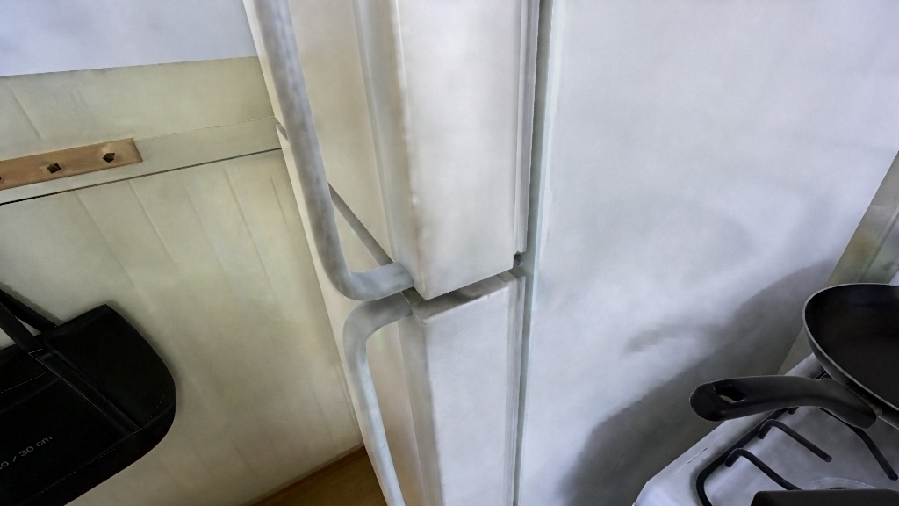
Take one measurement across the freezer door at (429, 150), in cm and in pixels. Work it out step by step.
Actual span ≈ 13.9 cm
Edge pixels: (291, 150), (531, 150)
Apparent span = 531 - 291 = 240 px
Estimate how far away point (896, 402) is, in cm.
39.5
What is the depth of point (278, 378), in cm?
111.1
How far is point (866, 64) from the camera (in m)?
0.385
